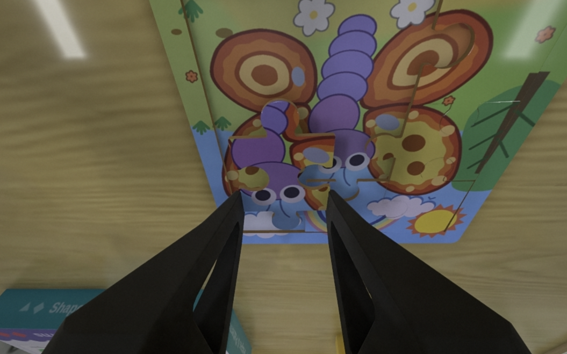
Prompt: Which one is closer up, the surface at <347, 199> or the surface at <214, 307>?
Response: surface at <214, 307>

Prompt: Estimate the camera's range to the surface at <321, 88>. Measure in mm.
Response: 96

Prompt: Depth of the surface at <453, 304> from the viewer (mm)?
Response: 49

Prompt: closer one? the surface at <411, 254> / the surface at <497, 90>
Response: surface at <411, 254>

